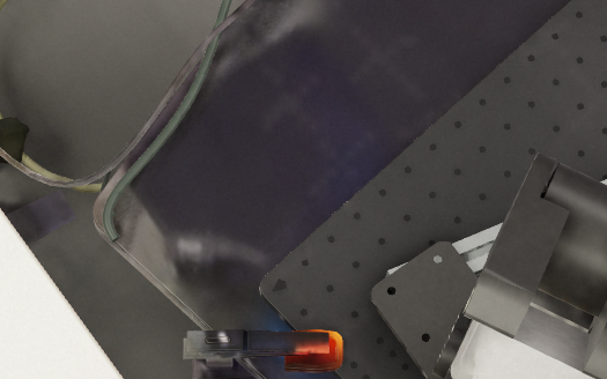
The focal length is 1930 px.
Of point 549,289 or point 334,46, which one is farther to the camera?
point 334,46

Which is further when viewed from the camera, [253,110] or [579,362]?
[253,110]

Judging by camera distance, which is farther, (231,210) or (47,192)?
(47,192)

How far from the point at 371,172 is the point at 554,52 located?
163 mm

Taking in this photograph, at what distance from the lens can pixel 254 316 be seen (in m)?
1.362

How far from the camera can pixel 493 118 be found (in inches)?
55.05

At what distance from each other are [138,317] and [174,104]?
729 mm

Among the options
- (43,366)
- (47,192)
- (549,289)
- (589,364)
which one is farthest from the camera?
(47,192)

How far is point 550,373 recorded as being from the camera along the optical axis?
2.928 feet

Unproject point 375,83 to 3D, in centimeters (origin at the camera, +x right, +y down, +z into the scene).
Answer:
(5.3, -7.8, 141.5)

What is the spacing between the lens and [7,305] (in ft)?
4.306

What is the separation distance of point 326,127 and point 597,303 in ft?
1.598

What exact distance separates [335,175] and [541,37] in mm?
184

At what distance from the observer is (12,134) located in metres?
2.042

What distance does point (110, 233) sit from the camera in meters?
1.361

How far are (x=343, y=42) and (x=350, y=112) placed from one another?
0.055 metres

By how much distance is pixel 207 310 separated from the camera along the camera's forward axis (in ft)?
4.467

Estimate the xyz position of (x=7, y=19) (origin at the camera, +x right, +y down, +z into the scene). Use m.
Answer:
(-0.336, -0.194, 2.189)

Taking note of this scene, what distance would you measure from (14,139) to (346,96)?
71.8cm

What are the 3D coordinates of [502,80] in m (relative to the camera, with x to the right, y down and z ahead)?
(0.145, -0.080, 1.407)

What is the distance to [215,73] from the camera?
4.632 ft

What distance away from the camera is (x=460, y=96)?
1.415m

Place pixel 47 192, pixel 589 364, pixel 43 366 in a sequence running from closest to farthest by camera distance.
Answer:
pixel 589 364
pixel 43 366
pixel 47 192
